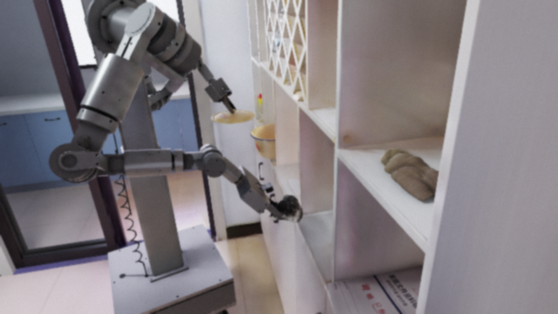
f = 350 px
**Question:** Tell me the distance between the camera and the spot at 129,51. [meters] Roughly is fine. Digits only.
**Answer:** 0.9

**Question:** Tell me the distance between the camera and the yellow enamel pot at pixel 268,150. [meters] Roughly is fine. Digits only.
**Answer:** 1.7

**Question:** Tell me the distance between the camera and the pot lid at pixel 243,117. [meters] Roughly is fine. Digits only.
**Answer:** 1.8

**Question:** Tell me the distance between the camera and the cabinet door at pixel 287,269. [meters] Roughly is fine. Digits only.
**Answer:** 1.6

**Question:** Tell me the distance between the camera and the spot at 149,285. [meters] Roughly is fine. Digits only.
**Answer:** 1.7

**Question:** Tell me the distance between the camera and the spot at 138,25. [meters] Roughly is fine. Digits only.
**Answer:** 0.9

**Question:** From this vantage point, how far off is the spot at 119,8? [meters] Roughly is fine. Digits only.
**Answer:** 1.1

